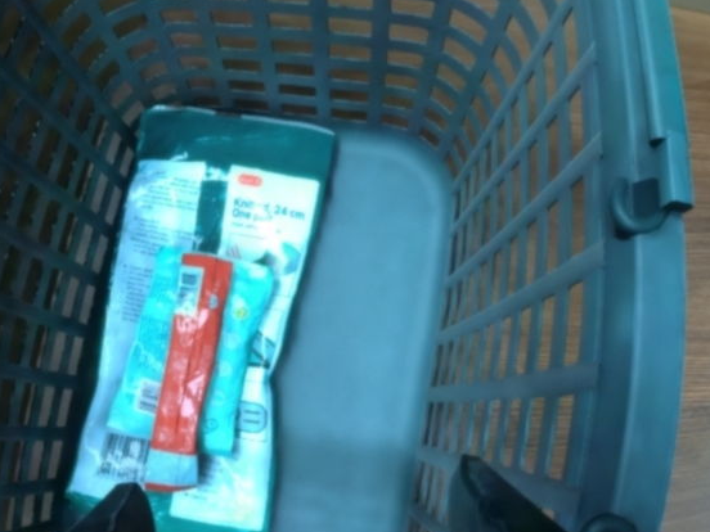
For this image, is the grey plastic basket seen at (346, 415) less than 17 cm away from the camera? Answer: No
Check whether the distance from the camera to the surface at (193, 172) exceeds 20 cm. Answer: Yes
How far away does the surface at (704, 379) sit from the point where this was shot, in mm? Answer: Estimated at 404 mm.
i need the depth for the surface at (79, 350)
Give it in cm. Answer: I'd estimate 40.2 cm.
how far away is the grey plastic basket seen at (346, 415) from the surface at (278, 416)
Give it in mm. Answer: Roughly 45 mm.
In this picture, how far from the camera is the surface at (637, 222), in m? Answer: I'd say 0.144 m.
